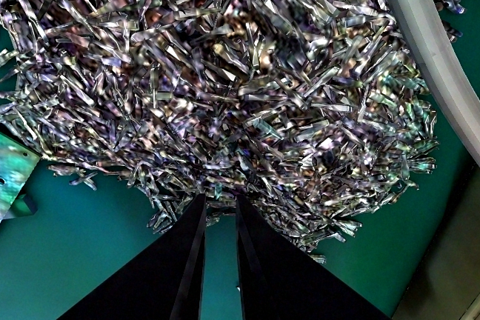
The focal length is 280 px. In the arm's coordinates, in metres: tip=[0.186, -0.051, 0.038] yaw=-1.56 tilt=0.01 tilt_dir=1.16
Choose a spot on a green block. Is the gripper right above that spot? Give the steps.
Green block: pixel (21, 206)
Where the gripper would land: (221, 191)
Gap right in the image ≈ -0.090 m
Gap up in the image ≈ -0.009 m
Image right, in the arm's axes = (cos(yaw), sin(yaw)) = (cos(-1.56), sin(-1.56)) = (0.011, -1.000)
Image up, in the arm's axes = (-sin(yaw), cos(yaw)) = (1.000, 0.011)
Move = gap right × image right + gap up × image up = -0.090 × (0.011, -1.000) + (-0.009) × (1.000, 0.011) = (-0.010, 0.090) m
New position = tip + move = (0.186, -0.051) + (-0.010, 0.090) = (0.176, 0.039) m
Length of the move = √((-0.010)² + 0.090²) = 0.091 m
Lined up (within 0.02 m)? 0.091 ≥ 0.02, so no
